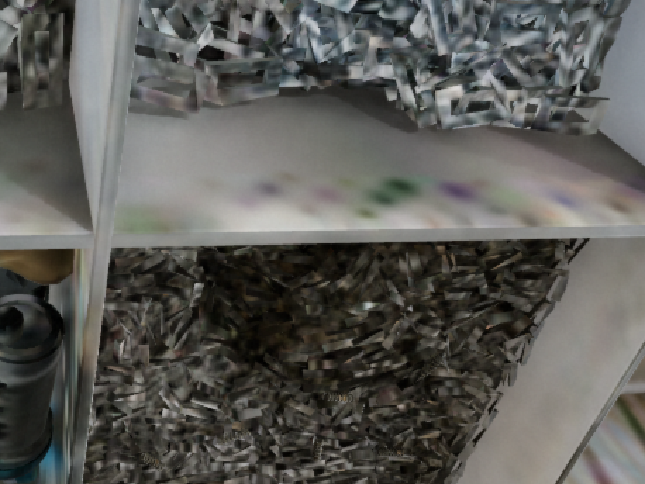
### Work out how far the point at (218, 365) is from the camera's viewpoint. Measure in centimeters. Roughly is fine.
The point at (218, 365) sits about 13 cm away.

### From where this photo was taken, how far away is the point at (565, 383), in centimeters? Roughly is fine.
I'd estimate 14 cm.

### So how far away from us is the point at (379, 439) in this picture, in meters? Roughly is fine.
It's about 0.15 m away.

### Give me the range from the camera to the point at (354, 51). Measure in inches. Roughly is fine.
That's 4 in.

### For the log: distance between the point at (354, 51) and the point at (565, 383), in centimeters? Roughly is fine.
Straight line: 7 cm.

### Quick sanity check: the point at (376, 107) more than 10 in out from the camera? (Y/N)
N

